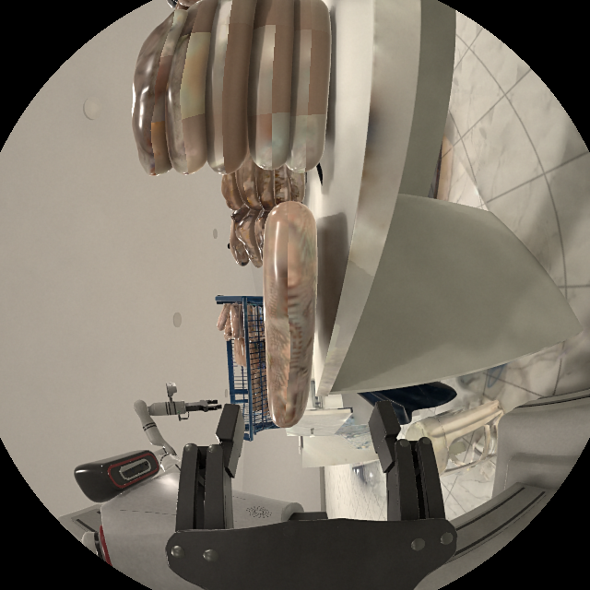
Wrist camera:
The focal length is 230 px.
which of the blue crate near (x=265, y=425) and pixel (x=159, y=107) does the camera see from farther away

The blue crate near (x=265, y=425)

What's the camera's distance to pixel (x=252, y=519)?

~0.208 meters

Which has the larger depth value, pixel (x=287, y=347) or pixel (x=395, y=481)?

Pixel (x=287, y=347)

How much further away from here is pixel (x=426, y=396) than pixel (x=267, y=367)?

~0.591 meters

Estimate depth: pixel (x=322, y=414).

~0.623 meters

